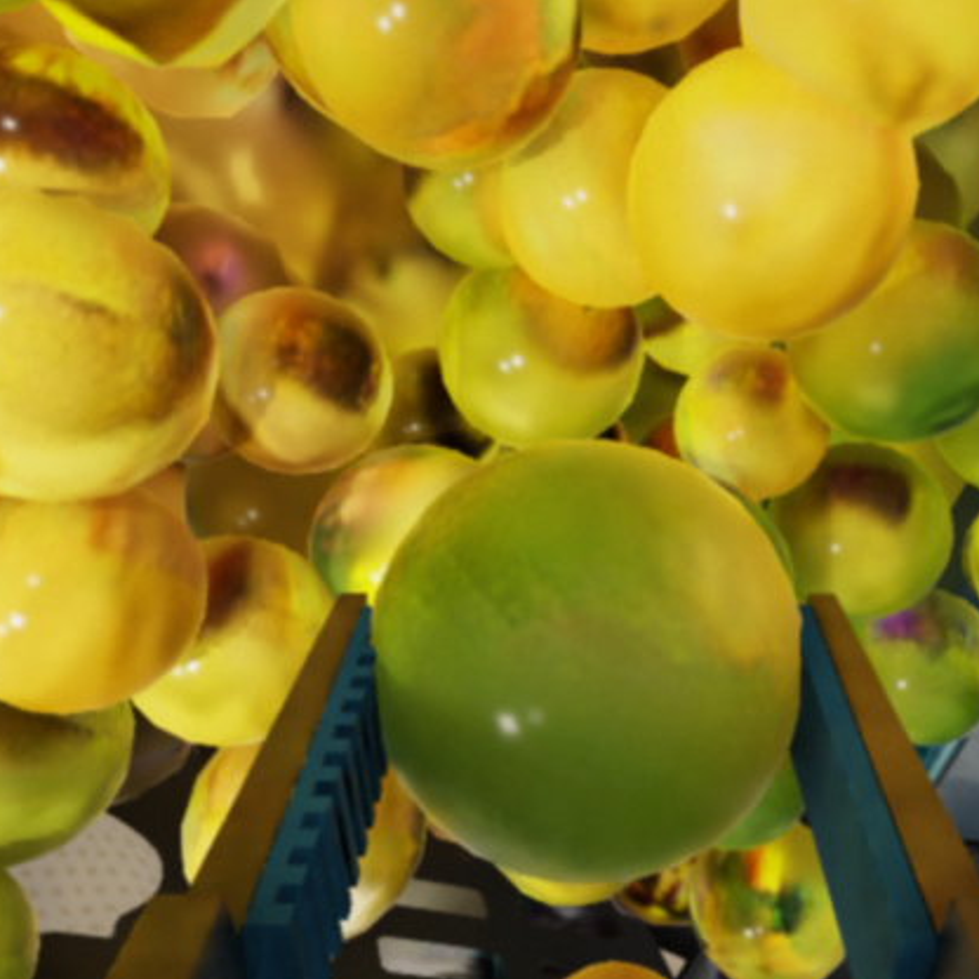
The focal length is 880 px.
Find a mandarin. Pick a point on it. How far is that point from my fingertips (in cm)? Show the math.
Where the fingertips would meet: at (586, 648), depth ~ 11.9 cm
Mandarin: at (15, 561), depth ~ 14.0 cm
Ahead = object depth - fingertip depth = 14.0 - 11.9 = 2.1 cm
Right of the fingertips ~ -9.1 cm
Down from the fingertips ~ -1.1 cm
Straight-line distance = sqrt(ahead**2 + right**2 + down**2) = sqrt(2.1**2 + (-9.1)**2 + (-1.1)**2) = 9.4 cm
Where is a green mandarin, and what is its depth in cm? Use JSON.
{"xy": [601, 657], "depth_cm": 9.1}
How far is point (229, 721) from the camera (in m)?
0.182
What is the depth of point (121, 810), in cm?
23.9
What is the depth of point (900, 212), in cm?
13.7
